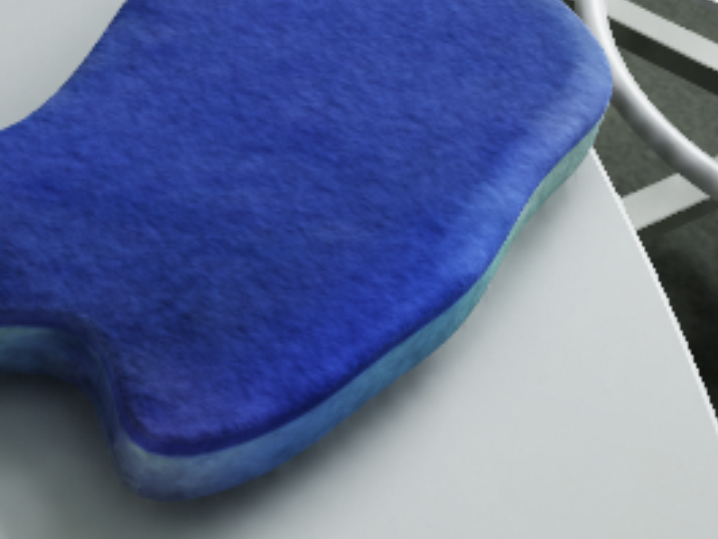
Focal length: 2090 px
Give me the range from the camera to the blue sponge at (272, 188).
around 306 mm
I'd like to know which is nearer the camera: the spot at pixel (594, 529) or the spot at pixel (480, 47).
the spot at pixel (594, 529)
In this picture, how far from the camera is the spot at pixel (396, 77)?
around 328 mm
Report the depth value at the spot at pixel (315, 85).
around 323 mm
How far away from the viewer does the spot at pixel (559, 410) sit?
around 305 mm
What distance separates the spot at pixel (396, 77) from the spot at pixel (480, 47)?
around 17 mm
How far is it from the blue sponge at (272, 188) over to the spot at pixel (594, 529)?
around 68 mm
How far away does the spot at pixel (470, 367) sit from the point where this was shot?
around 307 mm
